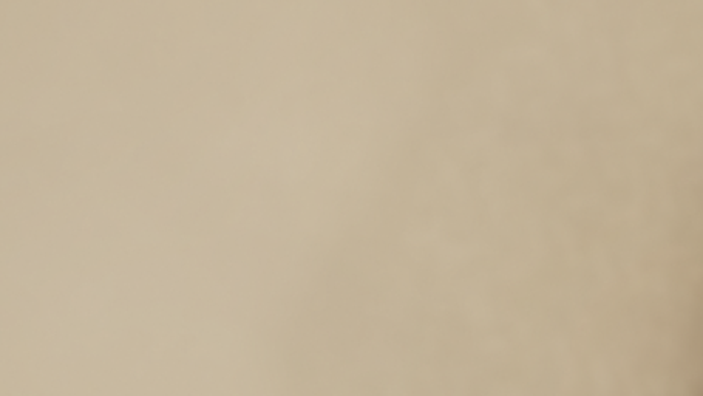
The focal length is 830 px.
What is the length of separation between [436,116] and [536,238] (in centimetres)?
4.9

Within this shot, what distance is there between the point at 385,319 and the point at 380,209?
0.098ft

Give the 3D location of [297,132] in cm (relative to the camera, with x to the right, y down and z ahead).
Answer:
(-1.3, -1.8, 22.6)

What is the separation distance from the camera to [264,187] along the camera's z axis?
0.221m

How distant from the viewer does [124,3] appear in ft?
0.701

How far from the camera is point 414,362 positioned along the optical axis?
0.230 meters

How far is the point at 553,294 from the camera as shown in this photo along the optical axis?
252 mm

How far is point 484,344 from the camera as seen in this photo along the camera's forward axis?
239mm

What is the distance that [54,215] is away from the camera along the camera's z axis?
0.201 meters

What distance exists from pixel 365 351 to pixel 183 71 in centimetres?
8.5

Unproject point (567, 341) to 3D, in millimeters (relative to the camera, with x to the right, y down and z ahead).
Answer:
(67, 44, 251)

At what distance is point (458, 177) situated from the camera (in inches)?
9.60

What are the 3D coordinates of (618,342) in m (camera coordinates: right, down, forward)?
(0.086, 0.047, 0.259)

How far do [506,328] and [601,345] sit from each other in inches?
1.46

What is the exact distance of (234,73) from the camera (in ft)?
0.728

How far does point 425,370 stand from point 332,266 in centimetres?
3.9

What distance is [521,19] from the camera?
0.859 feet
